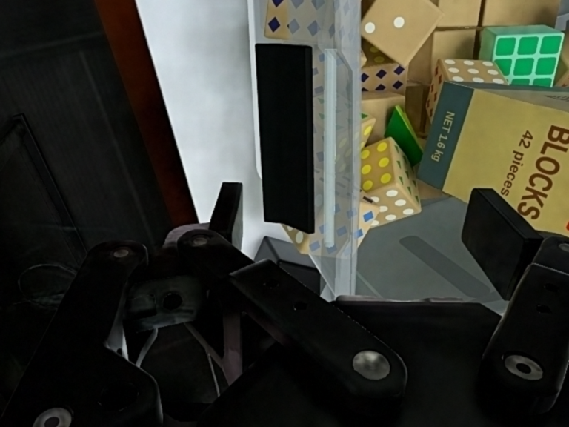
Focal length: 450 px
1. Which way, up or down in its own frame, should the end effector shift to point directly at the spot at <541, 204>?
down
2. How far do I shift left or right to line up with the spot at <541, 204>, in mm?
154 millimetres to the right
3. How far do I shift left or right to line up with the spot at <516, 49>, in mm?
197 millimetres to the right
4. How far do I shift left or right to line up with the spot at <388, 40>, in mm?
71 millimetres to the right
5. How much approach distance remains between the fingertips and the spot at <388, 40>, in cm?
26.4 centimetres
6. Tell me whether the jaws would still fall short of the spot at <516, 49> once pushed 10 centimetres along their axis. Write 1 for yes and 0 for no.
1
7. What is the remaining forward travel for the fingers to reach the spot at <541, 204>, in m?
0.120 metres
